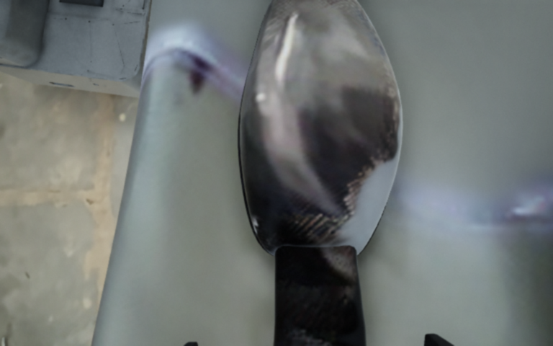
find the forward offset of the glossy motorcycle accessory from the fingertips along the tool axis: 1.6 centimetres ahead.
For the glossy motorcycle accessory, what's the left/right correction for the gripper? 0.6 centimetres to the right.
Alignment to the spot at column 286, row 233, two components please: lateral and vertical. Jog 0.7 centimetres to the left and 3.0 centimetres up.
